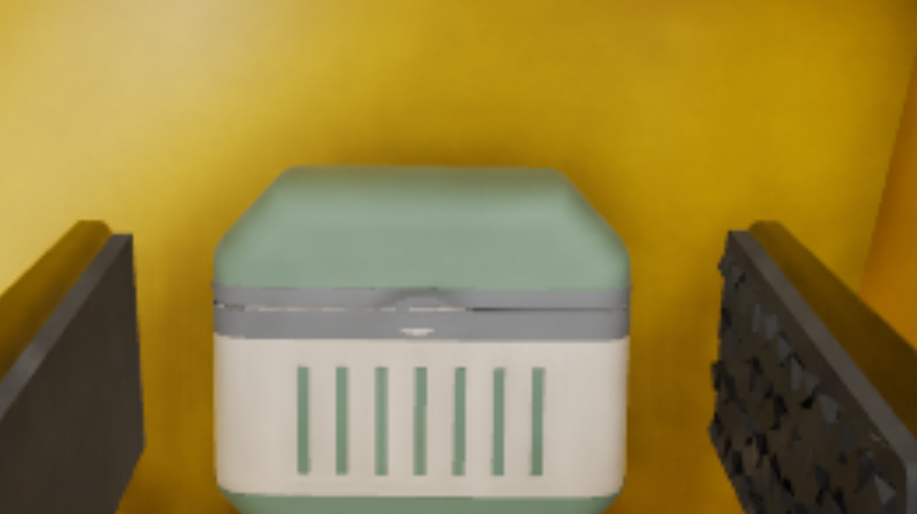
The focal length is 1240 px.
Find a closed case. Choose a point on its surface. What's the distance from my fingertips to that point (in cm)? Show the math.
Where the fingertips would meet: pixel (428, 338), depth ≈ 13.1 cm
Closed case: pixel (355, 305), depth ≈ 13.4 cm
Forward = object depth - fingertip depth = 13.4 - 13.1 = 0.3 cm
Right of the fingertips ≈ -0.8 cm
Down from the fingertips ≈ -0.3 cm
Straight-line distance = √(forward² + right² + down²) = √(0.3² + (-0.8)² + (-0.3)²) = 0.9 cm
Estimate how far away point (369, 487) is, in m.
0.136
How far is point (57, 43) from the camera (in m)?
0.153
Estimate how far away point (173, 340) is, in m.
0.157
